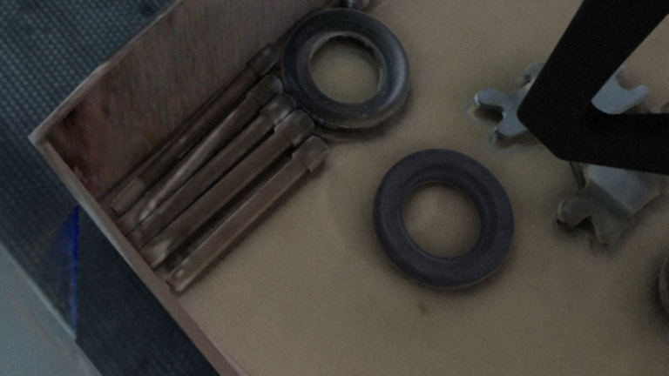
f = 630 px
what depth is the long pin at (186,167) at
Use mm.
185

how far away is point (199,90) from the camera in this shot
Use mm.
188

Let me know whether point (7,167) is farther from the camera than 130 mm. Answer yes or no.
yes

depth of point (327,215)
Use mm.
194

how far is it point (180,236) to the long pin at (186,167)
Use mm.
21

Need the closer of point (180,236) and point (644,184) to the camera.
point (180,236)

